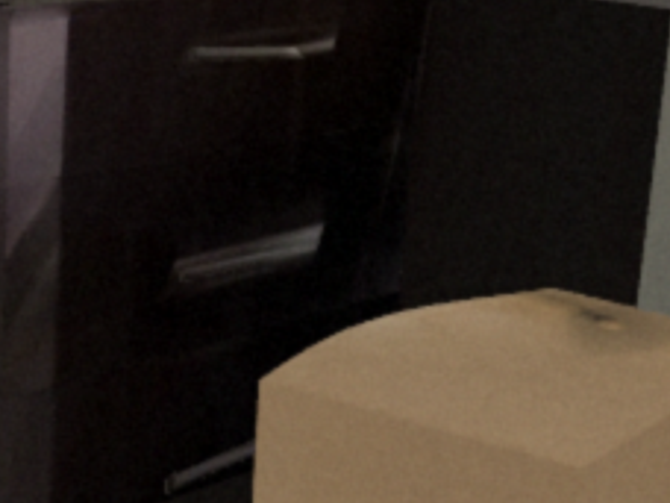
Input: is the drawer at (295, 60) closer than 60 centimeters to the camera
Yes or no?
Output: no
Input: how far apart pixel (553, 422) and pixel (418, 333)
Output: 20 centimeters
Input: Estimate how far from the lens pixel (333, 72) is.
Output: 162 centimeters
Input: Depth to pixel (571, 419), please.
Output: 134 centimeters
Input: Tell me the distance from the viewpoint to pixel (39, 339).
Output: 143 centimeters
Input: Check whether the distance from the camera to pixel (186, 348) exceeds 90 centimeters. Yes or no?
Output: yes
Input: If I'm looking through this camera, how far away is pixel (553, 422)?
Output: 133 centimeters
